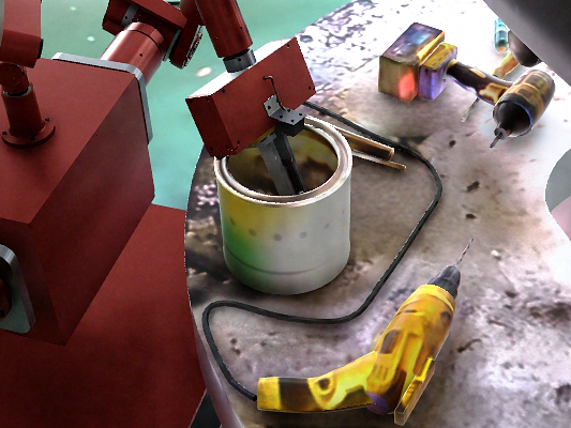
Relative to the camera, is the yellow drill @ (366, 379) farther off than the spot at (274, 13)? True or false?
false

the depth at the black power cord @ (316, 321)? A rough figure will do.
approx. 1.2m

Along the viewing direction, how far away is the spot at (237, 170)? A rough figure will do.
approx. 1.3m

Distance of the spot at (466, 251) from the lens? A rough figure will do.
approx. 1.3m

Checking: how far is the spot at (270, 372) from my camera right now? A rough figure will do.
approx. 1.1m

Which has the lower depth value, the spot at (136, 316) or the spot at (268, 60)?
the spot at (268, 60)

